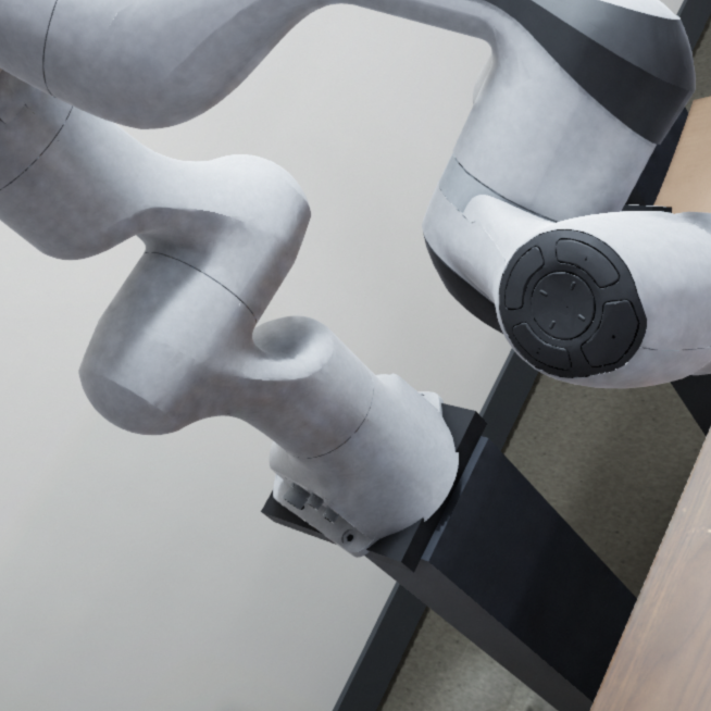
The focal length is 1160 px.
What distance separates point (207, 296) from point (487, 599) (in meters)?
0.501

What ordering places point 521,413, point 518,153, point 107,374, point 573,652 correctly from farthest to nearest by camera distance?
point 521,413
point 573,652
point 107,374
point 518,153

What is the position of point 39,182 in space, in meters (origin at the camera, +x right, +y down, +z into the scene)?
(-0.222, -0.122, 0.824)

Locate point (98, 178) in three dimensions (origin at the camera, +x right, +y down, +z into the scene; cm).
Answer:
(-18.5, -12.8, 84.3)

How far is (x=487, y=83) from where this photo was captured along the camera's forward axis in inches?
23.28

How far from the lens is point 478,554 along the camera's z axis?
1.204 m

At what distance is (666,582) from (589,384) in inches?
20.31

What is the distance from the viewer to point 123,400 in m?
0.906

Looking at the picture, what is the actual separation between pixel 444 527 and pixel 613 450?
1090mm

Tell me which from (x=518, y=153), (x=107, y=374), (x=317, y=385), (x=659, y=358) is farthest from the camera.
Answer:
(x=317, y=385)

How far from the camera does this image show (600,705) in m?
0.969

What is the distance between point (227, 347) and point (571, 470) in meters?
1.380

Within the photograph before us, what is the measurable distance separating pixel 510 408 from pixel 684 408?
33.8cm

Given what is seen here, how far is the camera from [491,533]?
1215 millimetres

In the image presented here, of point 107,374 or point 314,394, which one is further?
point 314,394

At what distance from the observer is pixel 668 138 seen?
1.360 m

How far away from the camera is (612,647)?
1.440m

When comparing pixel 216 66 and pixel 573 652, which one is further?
pixel 573 652

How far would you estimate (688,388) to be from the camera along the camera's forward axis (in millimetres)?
1731

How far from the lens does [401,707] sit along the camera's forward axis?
212.3 cm

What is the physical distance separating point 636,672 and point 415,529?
0.262m

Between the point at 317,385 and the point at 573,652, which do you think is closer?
the point at 317,385

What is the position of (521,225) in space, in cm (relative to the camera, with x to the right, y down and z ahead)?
(8.0, -6.2, 55.5)
